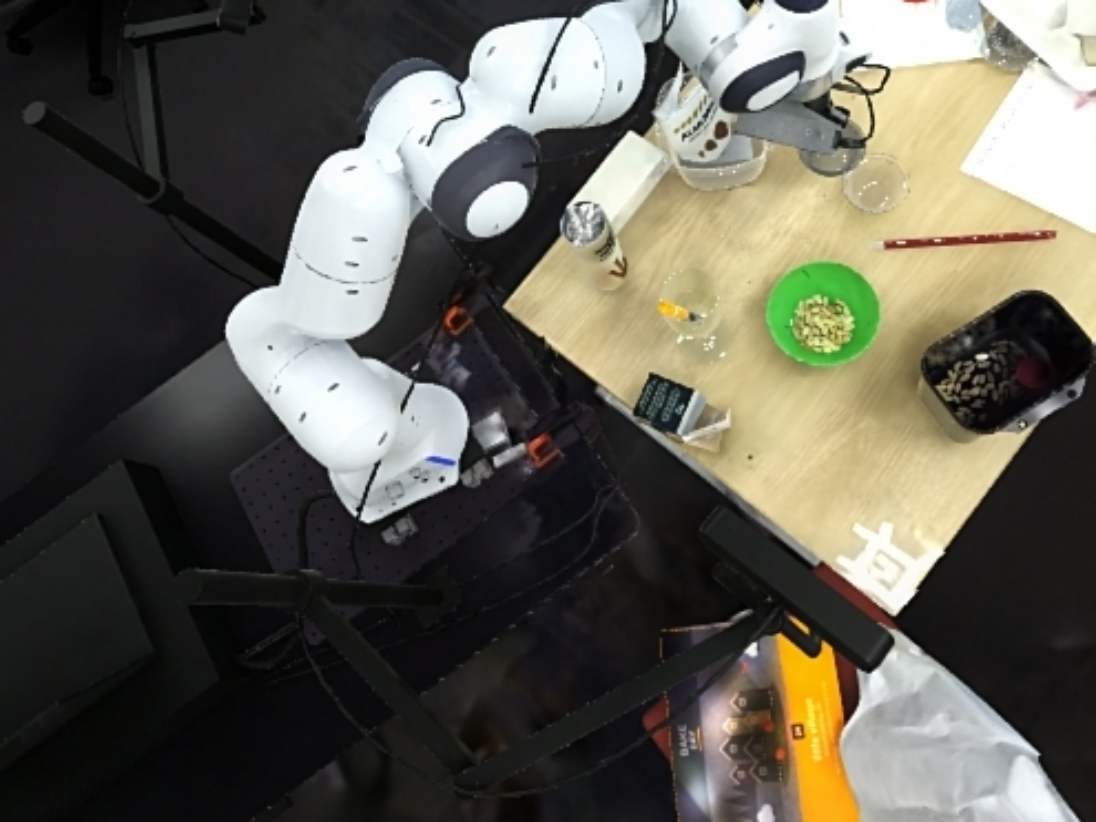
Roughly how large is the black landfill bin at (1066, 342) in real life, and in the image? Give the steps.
Real size ≈ 21.5 cm
Edges: (932, 416), (1077, 325)
Apparent size = √((1077 - 932)² + (416 - 325)²) = 171 px
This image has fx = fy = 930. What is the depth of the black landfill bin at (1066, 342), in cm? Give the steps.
Depth = focal length · real size / apparent size = 930 · 21.5 / 171 = 116.9 cm
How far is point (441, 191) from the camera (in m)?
0.865
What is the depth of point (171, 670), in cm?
131.0
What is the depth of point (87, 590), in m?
1.360
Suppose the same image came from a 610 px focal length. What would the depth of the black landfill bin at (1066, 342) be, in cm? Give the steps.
Depth = focal length · real size / apparent size = 610 · 21.5 / 171 = 76.7 cm
